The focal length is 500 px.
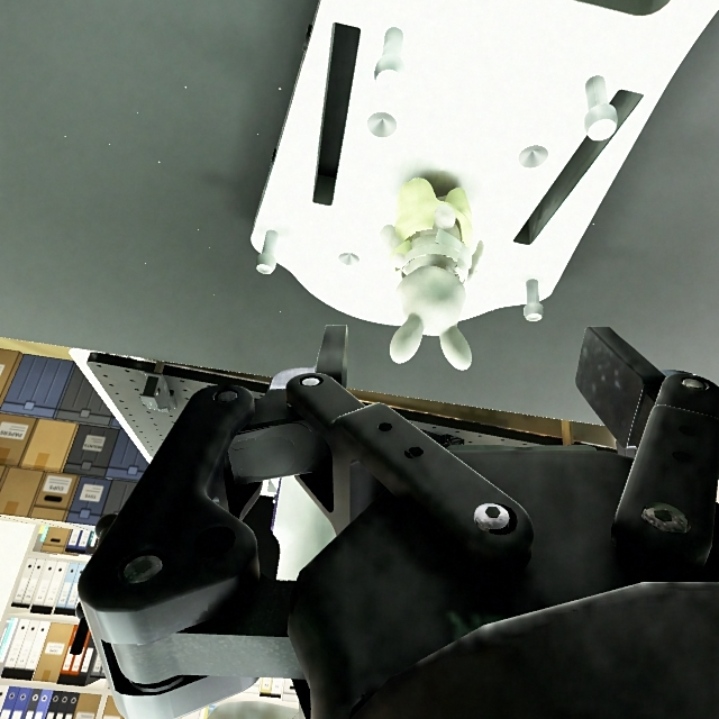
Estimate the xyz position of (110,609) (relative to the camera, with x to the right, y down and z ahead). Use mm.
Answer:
(-32, 32, 65)

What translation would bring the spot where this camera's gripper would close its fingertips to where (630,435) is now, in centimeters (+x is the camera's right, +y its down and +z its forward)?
(3.7, 2.6, -4.0)

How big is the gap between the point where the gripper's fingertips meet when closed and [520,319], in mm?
238

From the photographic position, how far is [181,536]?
0.074 metres

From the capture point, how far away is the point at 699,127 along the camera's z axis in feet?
0.747

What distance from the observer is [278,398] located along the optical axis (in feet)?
0.403

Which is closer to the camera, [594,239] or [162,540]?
[162,540]

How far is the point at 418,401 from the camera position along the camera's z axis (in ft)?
1.995

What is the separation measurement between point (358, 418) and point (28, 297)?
1.482ft

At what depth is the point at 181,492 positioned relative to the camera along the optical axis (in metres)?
0.083

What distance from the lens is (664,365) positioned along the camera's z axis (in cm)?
43.2

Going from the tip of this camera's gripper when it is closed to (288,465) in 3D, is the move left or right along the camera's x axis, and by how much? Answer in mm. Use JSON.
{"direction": "left", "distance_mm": 50}

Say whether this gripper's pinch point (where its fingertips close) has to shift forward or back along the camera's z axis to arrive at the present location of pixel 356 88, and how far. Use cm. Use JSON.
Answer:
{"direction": "forward", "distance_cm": 3.4}

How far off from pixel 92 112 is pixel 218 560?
0.266 meters

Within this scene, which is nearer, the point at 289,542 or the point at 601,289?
the point at 601,289

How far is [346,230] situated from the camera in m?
0.284

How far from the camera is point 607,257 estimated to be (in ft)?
1.031

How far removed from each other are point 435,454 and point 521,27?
0.168 m

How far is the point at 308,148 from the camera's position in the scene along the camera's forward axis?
23.5 cm

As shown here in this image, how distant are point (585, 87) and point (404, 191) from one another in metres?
0.084

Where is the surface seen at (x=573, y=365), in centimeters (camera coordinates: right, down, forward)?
(19.1, 0.6, 44.9)

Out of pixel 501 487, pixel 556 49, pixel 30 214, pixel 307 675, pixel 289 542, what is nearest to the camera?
pixel 307 675

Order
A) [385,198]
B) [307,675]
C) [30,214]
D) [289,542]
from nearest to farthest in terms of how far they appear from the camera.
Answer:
[307,675]
[385,198]
[30,214]
[289,542]

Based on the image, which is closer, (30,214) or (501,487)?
(501,487)

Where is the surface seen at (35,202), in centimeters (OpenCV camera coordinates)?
(-20.8, -10.0, 32.2)

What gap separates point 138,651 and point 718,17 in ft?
0.858

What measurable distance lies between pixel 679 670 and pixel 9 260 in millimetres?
468
